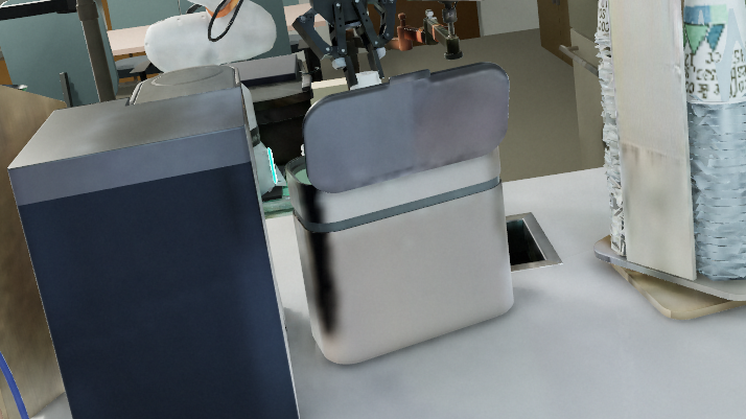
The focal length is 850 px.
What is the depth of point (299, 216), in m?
0.963
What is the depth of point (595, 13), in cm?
280.4
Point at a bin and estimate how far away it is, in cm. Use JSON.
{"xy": [410, 228], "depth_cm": 94.9}
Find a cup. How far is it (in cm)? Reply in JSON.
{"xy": [700, 83], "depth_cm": 91.9}
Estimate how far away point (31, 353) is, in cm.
93.5
